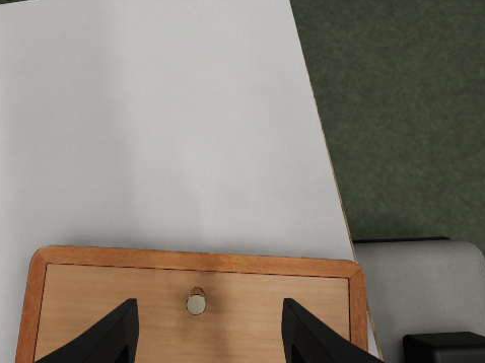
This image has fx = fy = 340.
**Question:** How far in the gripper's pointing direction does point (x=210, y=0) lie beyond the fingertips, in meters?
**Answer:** Roughly 0.156 meters.

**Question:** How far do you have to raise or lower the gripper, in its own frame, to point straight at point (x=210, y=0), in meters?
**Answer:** 0.120 meters up.

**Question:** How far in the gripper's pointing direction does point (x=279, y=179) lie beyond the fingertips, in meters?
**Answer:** Roughly 0.097 meters.

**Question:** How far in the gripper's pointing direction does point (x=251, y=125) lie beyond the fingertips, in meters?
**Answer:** Roughly 0.114 meters.

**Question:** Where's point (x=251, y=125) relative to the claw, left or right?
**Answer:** Right.

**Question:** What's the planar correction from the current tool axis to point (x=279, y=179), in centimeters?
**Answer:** 4.1 centimeters to the right, 1.5 centimeters up.

